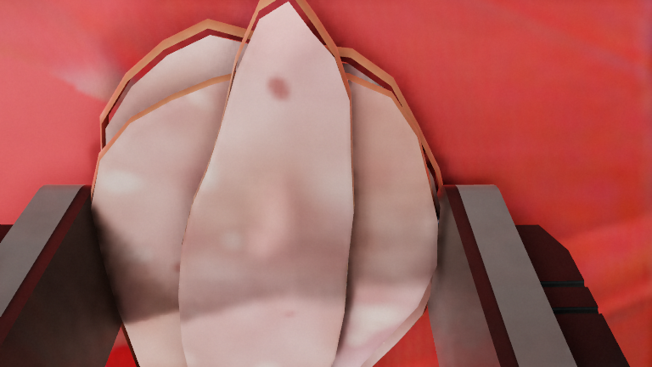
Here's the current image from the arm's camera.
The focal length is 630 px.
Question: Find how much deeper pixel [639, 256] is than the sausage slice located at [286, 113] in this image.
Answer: 3.1cm

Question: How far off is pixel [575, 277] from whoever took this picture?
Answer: 7.0cm

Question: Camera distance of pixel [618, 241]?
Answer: 9.6cm

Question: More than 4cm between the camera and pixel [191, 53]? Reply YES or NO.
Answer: YES

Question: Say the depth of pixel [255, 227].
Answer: 7.5cm

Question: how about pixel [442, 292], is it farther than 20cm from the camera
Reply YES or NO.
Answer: NO

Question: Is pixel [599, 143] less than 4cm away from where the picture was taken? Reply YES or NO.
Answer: NO

